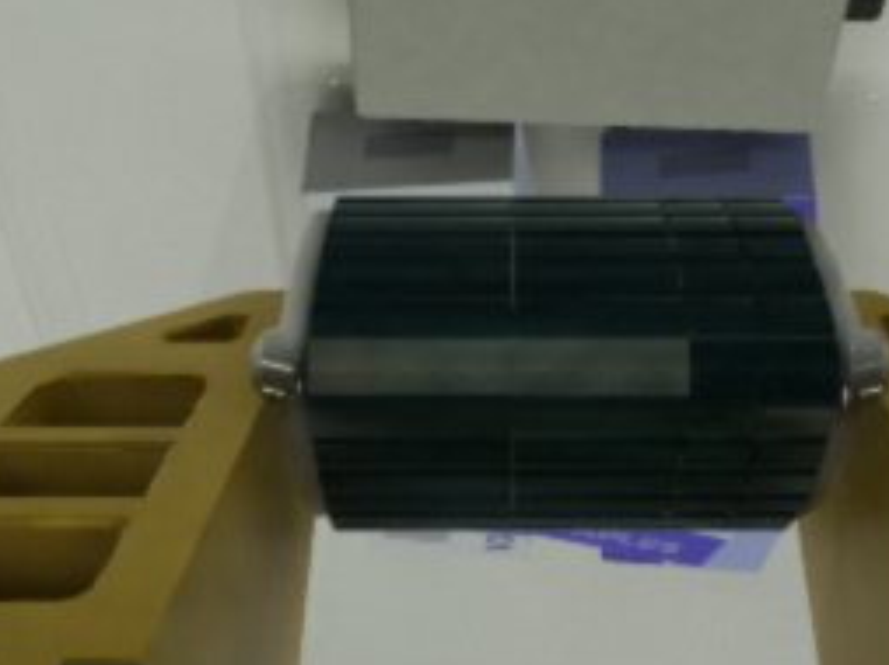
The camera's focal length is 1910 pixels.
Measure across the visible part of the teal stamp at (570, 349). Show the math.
Actual size ≈ 2.4 cm
Endpoints: (570, 196), (570, 531)
Apparent size = 531 - 196 = 335 px
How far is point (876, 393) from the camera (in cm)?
12.0
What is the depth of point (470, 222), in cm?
13.3
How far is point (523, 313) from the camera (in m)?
0.121
